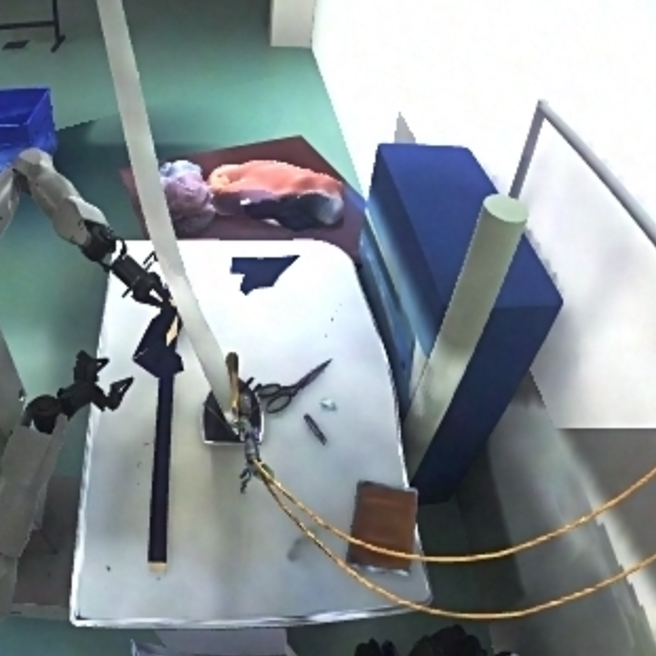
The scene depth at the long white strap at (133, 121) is 0.99m.
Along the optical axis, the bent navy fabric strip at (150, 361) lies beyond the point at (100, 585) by 0.26m.
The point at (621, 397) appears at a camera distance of 1.30m.
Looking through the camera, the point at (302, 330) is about 1.76m away.
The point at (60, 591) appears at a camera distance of 1.60m.
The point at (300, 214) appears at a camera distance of 2.32m.
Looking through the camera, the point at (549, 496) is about 1.62m away.
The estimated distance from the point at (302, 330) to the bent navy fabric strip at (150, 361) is 0.52m.
